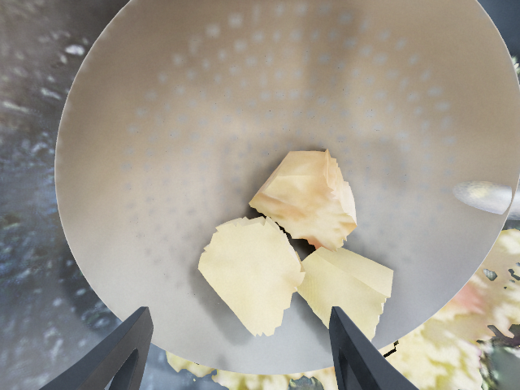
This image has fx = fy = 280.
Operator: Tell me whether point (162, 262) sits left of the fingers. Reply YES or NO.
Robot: YES.
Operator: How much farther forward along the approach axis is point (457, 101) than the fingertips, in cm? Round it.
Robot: 10 cm.
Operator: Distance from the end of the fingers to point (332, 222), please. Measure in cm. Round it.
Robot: 12 cm.
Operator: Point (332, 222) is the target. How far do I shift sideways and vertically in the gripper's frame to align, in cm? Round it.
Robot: 6 cm to the right and 2 cm down.
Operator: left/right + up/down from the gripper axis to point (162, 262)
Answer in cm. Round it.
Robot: 7 cm to the left and 4 cm down.
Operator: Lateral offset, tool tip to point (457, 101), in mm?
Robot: 131 mm to the right.
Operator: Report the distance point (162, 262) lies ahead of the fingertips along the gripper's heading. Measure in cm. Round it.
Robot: 8 cm.
